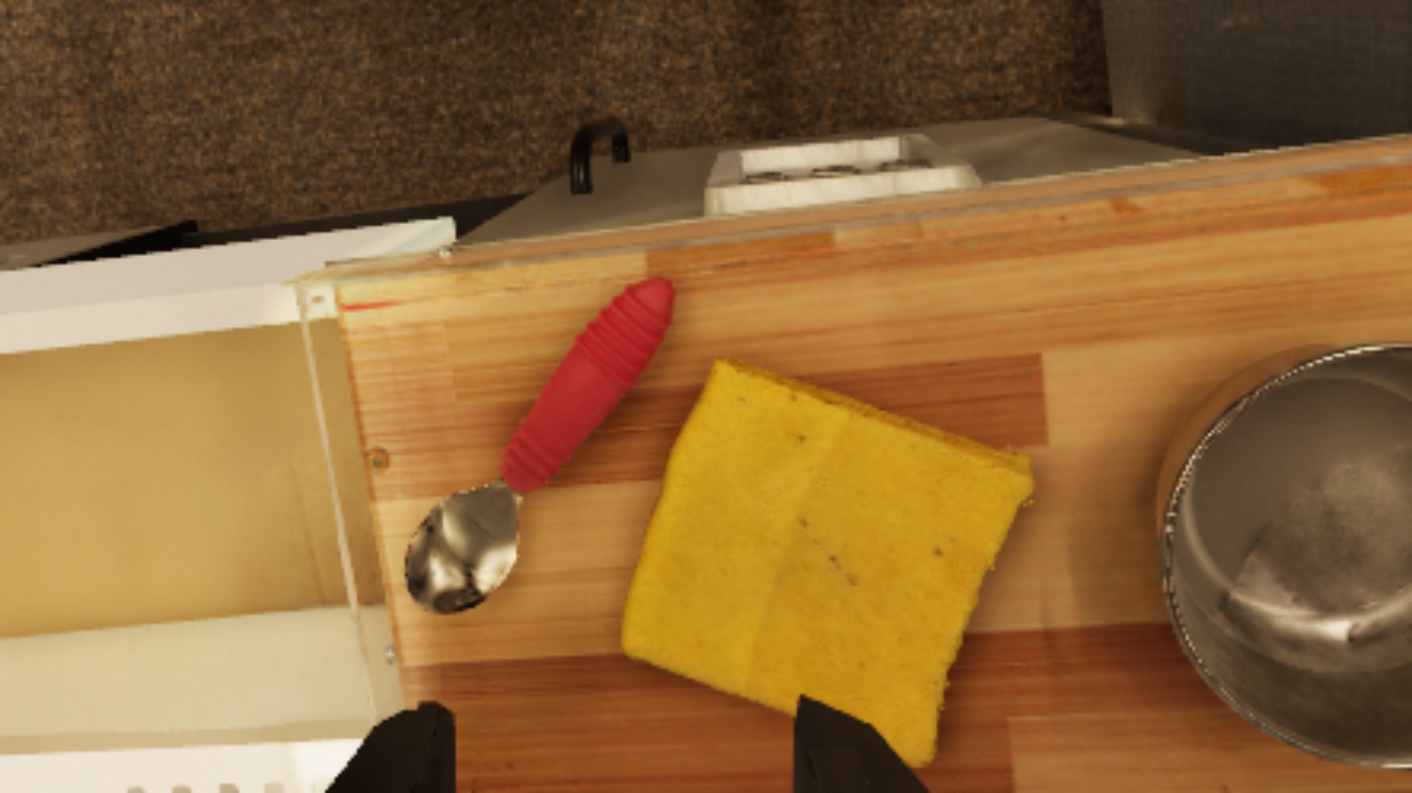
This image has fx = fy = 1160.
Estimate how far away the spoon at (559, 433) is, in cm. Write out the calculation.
Physical size ≈ 13.4 cm
Edge pixels: (417, 604), (675, 296)
Size in the image = √((675 − 417)² + (604 − 296)²) = 402 px
Depth = focal length × physical size / size in the image = 1160 × 13.4 / 402 = 38.7 cm
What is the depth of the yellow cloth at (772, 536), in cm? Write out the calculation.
Physical size ≈ 10.1 cm
Edge pixels: (659, 493), (969, 611)
Size in the image = √((969 − 659)² + (611 − 493)²) = 332 px
Depth = focal length × physical size / size in the image = 1160 × 10.1 / 332 = 35.3 cm
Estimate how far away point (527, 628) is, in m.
0.39
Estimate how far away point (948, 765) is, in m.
0.38
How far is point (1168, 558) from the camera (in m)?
0.31
